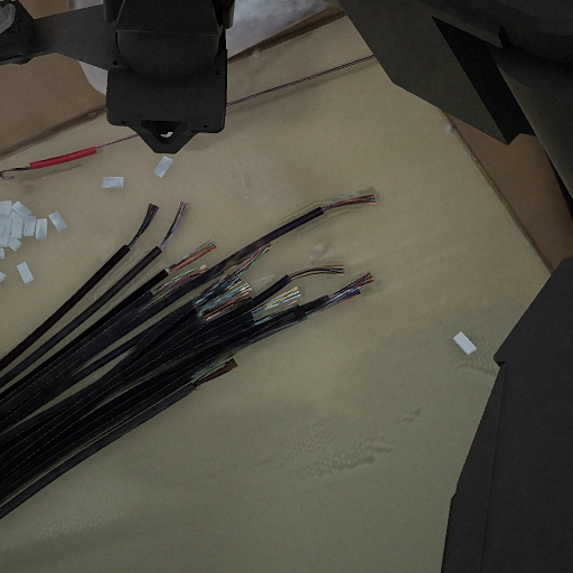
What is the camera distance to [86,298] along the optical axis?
31.23 inches

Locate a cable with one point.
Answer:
(151, 208)

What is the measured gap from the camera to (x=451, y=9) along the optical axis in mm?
413

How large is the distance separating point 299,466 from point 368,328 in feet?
0.316

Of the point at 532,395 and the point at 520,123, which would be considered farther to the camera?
the point at 520,123

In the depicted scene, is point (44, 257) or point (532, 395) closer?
point (532, 395)

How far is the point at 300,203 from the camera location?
0.812 meters

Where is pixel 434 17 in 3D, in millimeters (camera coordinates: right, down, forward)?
(51, -92, 431)

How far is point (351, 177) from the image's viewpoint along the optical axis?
81.7cm

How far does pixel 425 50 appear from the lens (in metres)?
0.465

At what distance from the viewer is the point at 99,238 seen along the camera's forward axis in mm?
813

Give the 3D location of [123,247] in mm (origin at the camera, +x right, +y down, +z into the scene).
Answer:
(-103, -25, 801)

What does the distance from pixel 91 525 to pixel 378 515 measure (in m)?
0.164

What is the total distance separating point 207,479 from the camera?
72.8cm

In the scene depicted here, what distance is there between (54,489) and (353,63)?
0.347m

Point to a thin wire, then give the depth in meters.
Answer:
[45,162], 0.835 meters

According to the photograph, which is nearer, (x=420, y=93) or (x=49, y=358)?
(x=420, y=93)

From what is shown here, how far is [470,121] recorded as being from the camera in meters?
0.494

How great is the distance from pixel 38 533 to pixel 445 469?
23.6 centimetres
